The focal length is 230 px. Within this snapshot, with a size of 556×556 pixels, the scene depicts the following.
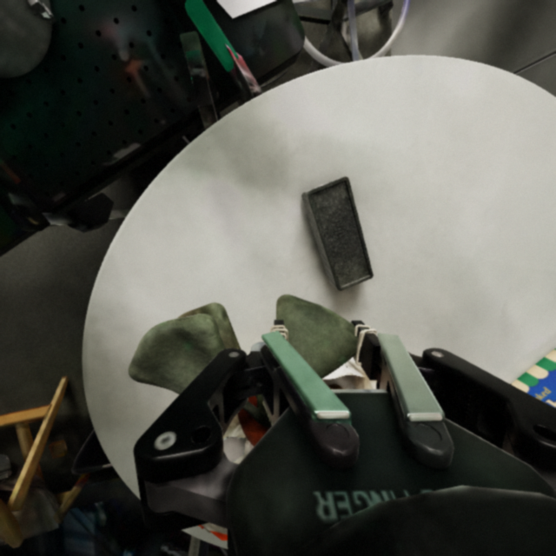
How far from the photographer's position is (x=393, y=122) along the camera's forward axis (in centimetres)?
26.5

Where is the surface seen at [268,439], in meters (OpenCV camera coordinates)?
(-0.003, 0.049, 0.069)

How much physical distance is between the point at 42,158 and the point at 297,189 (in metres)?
0.33

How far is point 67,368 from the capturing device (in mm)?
1438

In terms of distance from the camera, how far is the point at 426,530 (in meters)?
0.03

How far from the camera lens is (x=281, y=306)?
166 mm

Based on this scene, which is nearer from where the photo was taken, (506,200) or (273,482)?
(273,482)

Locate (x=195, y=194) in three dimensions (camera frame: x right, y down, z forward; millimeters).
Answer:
(-94, -96, 262)

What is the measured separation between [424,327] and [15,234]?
0.62 meters

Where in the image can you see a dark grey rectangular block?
(338, 259)

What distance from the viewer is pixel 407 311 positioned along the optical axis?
0.34 metres

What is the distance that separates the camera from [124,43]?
274 mm

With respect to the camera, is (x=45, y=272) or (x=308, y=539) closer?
(x=308, y=539)

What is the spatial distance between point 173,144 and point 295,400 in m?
1.03

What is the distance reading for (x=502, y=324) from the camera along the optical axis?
1.227ft

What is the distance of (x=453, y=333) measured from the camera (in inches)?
14.44

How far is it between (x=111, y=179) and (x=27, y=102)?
0.11m

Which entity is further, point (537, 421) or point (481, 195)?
point (481, 195)
